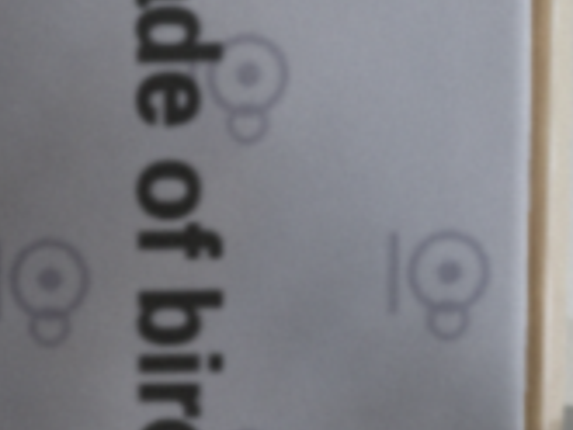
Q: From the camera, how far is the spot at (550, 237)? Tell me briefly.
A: Somewhere near 366 mm.
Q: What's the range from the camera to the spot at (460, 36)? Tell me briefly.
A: Roughly 167 mm.
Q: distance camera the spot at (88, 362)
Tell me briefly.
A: 170 mm.
